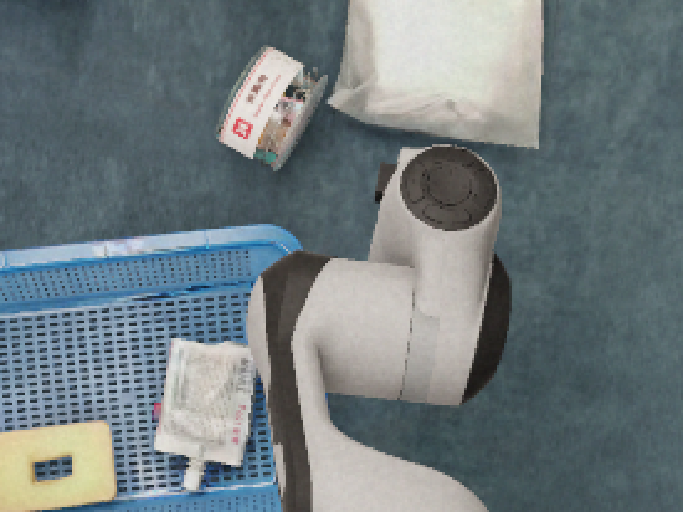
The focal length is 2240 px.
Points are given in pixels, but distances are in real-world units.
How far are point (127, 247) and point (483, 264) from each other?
465 millimetres

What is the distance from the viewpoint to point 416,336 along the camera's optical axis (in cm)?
157.1

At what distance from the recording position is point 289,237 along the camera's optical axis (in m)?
1.957

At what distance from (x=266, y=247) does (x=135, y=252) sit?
0.113 meters

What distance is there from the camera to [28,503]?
2004 mm

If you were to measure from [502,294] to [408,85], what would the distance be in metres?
0.482

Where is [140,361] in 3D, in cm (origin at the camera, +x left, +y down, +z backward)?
(18.1, 9.5, -204.0)

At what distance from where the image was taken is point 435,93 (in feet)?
6.715

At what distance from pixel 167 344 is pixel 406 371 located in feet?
1.658

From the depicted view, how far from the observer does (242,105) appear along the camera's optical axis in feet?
6.470

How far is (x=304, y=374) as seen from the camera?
1.523 meters

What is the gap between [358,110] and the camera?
2.062 metres

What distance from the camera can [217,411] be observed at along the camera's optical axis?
2014 millimetres

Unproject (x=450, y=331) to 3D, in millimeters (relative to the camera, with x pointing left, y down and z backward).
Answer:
(-76, 53, -1572)
